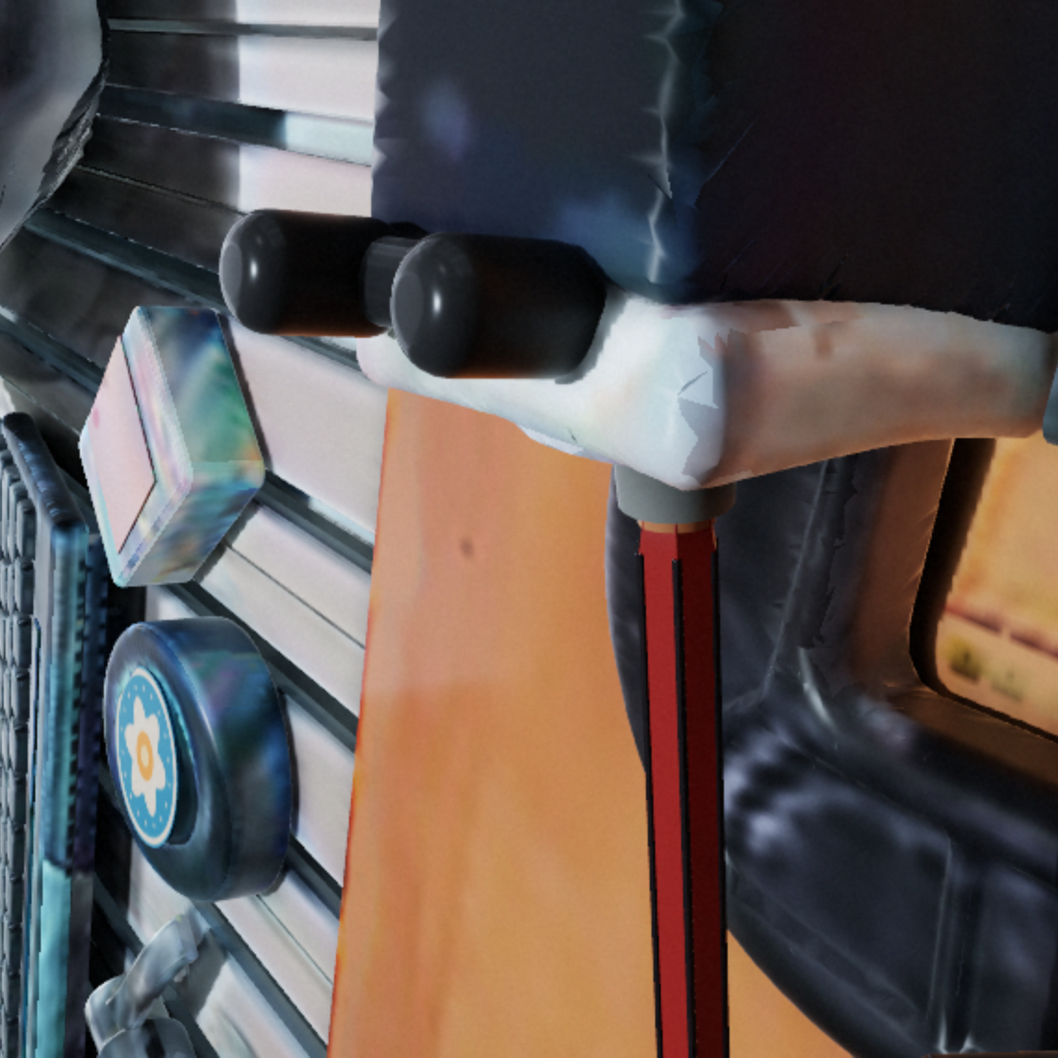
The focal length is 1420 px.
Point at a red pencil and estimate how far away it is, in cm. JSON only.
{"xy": [680, 563], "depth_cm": 11.0}
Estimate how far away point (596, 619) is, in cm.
24.7
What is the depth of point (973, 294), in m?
0.110
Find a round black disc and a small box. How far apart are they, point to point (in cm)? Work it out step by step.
Round black disc: pixel (160, 698), depth ≈ 36.6 cm
Small box: pixel (192, 411), depth ≈ 35.8 cm
Offset in the image plane ≈ 7.4 cm
Depth offset = 36.6 - 35.8 = 0.8 cm
Total distance = sqrt(offset in the image plane^2 + depth offset^2) = sqrt(7.4^2 + 0.8^2) = 7.4 cm
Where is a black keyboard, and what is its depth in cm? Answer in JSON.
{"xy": [32, 1008], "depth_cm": 47.2}
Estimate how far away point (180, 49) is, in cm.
39.7
